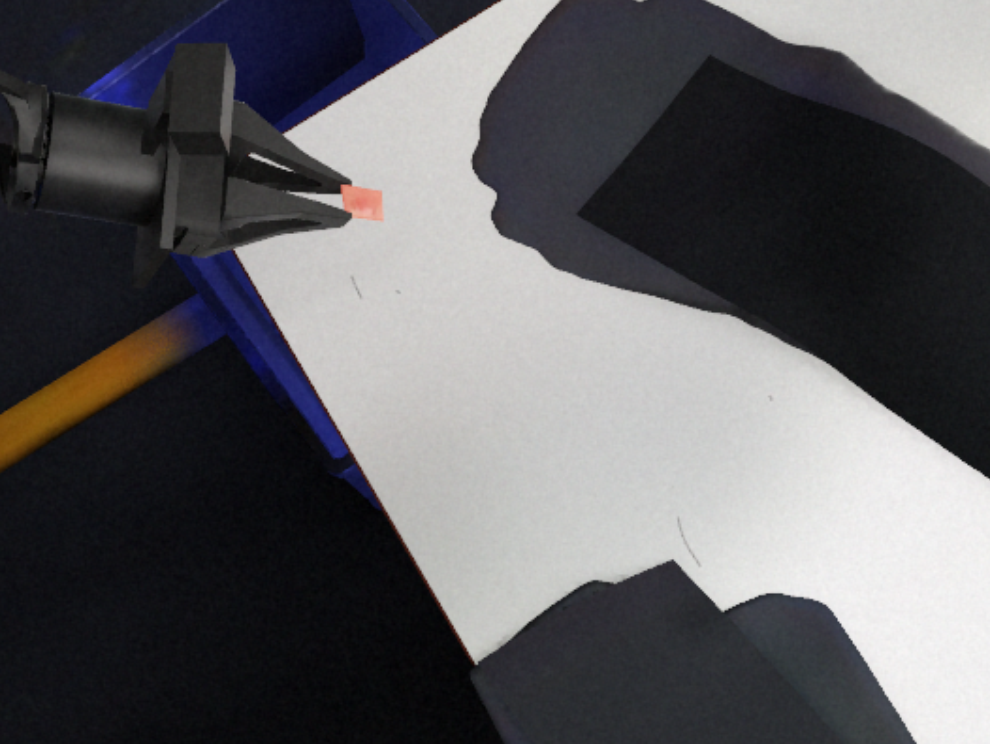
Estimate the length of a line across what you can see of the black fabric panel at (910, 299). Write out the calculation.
Real span ≈ 11.9 cm
Edge pixels: (856, 384), (986, 184)
Apparent span = √((986 − 856)² + (384 − 184)²) = 239 px
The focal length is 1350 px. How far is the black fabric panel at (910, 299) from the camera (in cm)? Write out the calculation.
Depth = focal length × real span ÷ apparent span = 1350 × 11.9 ÷ 239 = 67.2 cm
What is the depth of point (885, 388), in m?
0.690
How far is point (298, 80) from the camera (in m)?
1.634
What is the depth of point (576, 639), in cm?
68.5
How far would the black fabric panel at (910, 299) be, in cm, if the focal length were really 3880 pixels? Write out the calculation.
Depth = focal length × real span ÷ apparent span = 3880 × 11.9 ÷ 239 = 193.2 cm
